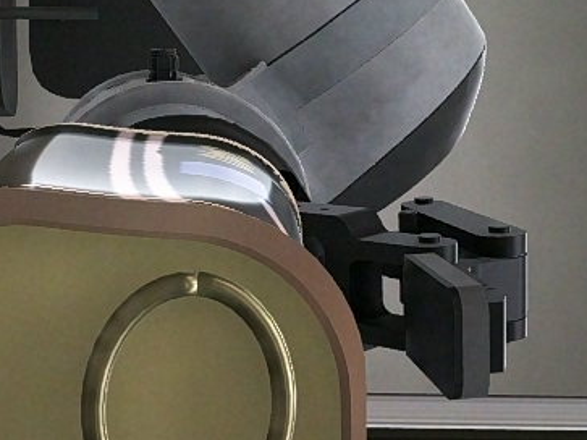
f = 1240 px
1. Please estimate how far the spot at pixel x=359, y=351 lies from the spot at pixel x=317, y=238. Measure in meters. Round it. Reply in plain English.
The straight-line distance between the spot at pixel x=359, y=351 and the spot at pixel x=317, y=238 is 0.17 meters.
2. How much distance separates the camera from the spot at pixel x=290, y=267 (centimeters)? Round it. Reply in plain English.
The spot at pixel x=290, y=267 is at a depth of 11 centimeters.
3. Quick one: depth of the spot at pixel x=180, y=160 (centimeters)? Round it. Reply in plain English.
The distance from the camera to the spot at pixel x=180, y=160 is 18 centimeters.
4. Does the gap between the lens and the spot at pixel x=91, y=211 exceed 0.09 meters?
Yes.
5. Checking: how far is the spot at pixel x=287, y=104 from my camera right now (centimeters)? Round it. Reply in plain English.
The spot at pixel x=287, y=104 sits 44 centimeters from the camera.
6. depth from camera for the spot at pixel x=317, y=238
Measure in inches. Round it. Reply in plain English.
Relative to the camera, the spot at pixel x=317, y=238 sits at a depth of 11 inches.
